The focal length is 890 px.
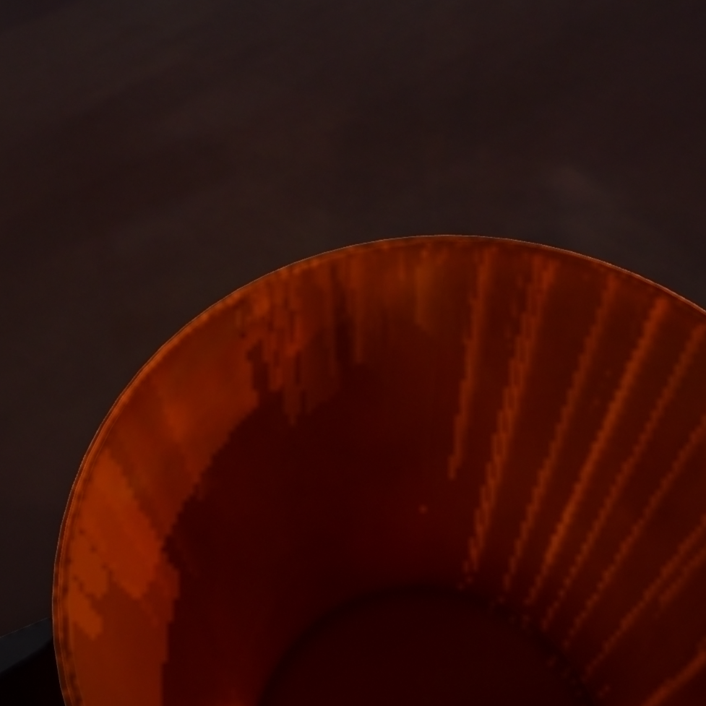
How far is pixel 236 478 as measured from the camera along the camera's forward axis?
0.386ft

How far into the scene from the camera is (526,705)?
0.151 m

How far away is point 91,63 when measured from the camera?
0.904 ft

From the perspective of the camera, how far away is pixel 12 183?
0.241 metres

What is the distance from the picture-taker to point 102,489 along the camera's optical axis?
8.9 centimetres

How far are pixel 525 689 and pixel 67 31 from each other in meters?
0.243

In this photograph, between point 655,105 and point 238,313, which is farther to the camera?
point 655,105

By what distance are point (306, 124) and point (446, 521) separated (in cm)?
14.5

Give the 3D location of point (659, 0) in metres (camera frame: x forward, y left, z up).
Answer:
(0.295, -0.102, 0.118)

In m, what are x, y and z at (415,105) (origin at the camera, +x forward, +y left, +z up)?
(0.260, -0.018, 0.073)

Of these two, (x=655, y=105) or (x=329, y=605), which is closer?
(x=329, y=605)

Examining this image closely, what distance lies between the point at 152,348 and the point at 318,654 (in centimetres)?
8.2

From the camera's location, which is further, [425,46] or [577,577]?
[425,46]

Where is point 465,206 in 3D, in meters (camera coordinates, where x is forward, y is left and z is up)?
(0.233, -0.029, 0.039)

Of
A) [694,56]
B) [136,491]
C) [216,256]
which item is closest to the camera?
[136,491]

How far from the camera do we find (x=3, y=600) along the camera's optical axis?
0.548ft

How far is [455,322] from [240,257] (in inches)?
4.60

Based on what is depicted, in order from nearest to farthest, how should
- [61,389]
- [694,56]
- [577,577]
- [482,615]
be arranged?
[577,577]
[482,615]
[61,389]
[694,56]

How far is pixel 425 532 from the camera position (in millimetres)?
151

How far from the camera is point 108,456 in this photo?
0.089 metres

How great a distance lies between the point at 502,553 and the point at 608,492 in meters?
0.031

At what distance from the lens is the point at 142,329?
0.682ft

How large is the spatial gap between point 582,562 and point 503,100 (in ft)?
0.538
